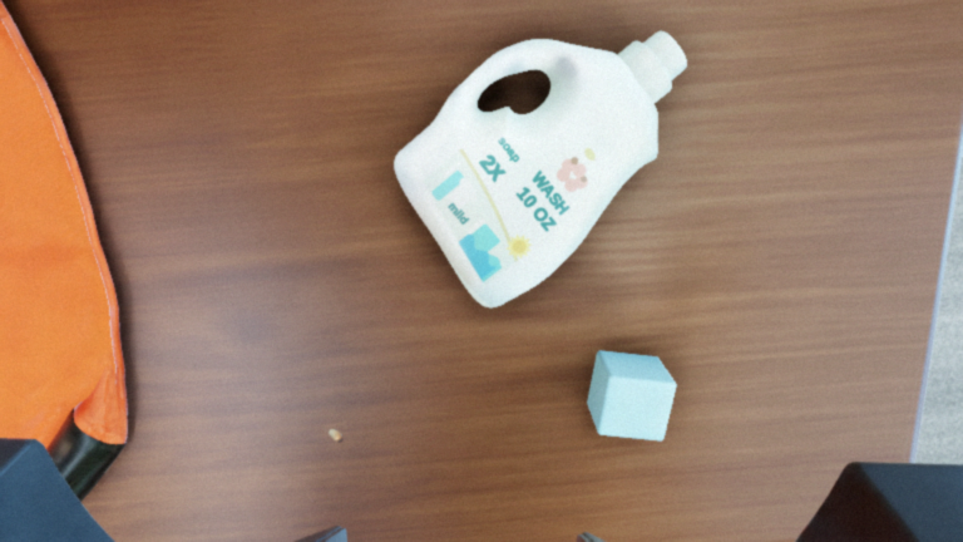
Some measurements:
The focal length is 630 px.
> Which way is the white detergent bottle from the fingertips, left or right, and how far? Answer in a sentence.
The sideways correction needed to align the end effector with the white detergent bottle is 1.8 centimeters to the right.
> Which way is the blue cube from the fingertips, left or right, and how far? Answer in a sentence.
The sideways correction needed to align the end effector with the blue cube is 5.4 centimeters to the right.
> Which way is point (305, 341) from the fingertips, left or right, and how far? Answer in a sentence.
The sideways correction needed to align the end effector with point (305, 341) is 6.1 centimeters to the left.
